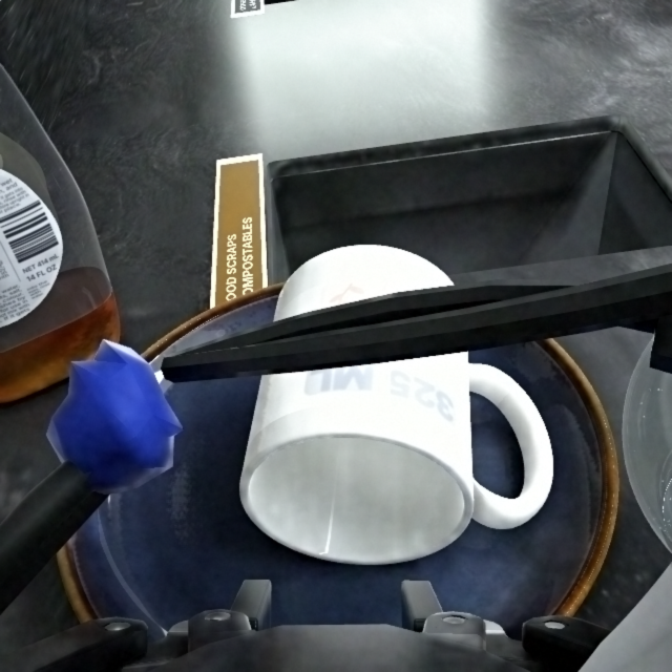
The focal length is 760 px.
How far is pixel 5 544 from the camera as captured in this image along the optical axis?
0.298 ft

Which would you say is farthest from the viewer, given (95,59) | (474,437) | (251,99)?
(95,59)

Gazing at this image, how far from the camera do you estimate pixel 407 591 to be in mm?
181

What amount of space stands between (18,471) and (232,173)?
0.26 meters

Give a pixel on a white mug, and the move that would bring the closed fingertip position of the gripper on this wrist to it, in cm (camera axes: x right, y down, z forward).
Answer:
[390,489], offset (2.2, -1.1, 11.4)

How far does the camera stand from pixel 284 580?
290mm

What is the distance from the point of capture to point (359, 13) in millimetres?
717

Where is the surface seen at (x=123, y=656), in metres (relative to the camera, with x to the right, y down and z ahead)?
(-0.038, 0.058, 0.138)

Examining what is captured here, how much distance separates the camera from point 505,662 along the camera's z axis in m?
0.07

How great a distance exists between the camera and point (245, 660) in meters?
0.06

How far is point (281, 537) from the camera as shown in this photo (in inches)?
11.11

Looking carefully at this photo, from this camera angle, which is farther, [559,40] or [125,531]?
[559,40]

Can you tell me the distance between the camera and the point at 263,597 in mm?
175

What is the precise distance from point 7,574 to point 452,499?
0.21 meters

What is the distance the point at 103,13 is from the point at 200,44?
0.16 m

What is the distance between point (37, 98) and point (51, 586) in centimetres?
41.3

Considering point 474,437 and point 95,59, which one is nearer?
point 474,437

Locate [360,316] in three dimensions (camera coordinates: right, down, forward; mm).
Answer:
(3, -2, 79)
